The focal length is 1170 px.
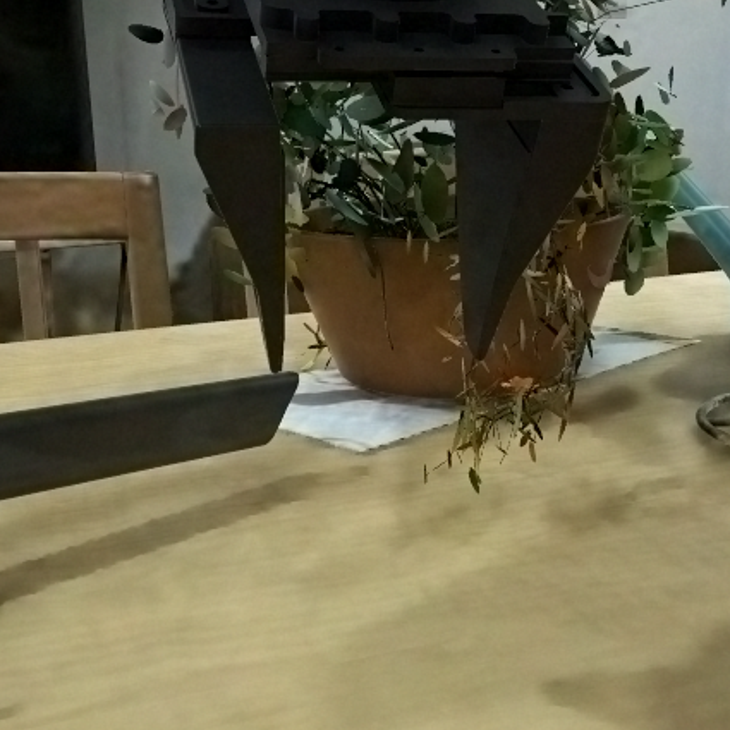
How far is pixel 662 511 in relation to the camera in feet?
1.543

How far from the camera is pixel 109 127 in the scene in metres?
2.150

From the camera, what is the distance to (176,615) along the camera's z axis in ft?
1.309

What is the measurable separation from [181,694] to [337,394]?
1.079ft

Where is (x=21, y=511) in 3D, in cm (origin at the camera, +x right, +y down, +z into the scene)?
(-14.5, 6.1, 50.7)

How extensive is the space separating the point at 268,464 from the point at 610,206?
273 mm

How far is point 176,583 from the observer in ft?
1.395

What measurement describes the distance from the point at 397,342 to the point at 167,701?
308 mm

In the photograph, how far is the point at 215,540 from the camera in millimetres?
464

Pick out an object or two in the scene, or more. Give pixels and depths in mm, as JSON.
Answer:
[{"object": "green plant", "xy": [340, 265], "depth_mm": 614}]

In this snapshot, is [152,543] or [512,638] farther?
[152,543]

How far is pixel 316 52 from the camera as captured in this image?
0.920ft

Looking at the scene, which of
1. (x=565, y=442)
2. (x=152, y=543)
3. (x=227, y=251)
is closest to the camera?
(x=152, y=543)

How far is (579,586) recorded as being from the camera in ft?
1.328

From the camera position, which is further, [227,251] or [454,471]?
[227,251]

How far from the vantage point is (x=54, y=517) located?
0.497m

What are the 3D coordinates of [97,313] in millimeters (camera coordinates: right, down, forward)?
(-499, -97, 2210)

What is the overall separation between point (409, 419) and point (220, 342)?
0.840ft
